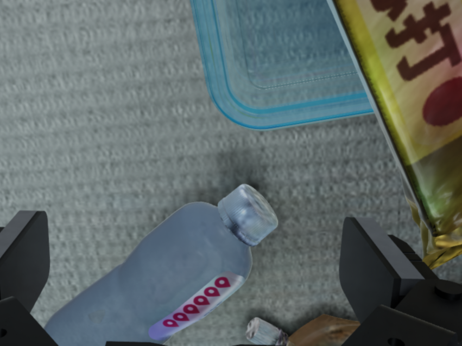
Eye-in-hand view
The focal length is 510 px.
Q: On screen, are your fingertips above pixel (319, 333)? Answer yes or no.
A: yes
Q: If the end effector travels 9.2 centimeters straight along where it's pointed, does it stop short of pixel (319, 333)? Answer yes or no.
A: yes
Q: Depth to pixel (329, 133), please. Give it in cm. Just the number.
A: 28.7
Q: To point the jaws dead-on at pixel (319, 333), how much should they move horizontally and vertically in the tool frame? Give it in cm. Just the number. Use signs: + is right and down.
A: 8.1, 13.7
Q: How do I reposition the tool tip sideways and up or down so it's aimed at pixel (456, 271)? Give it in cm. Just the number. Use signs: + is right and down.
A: 16.1, 9.1
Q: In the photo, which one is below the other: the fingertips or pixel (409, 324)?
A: pixel (409, 324)
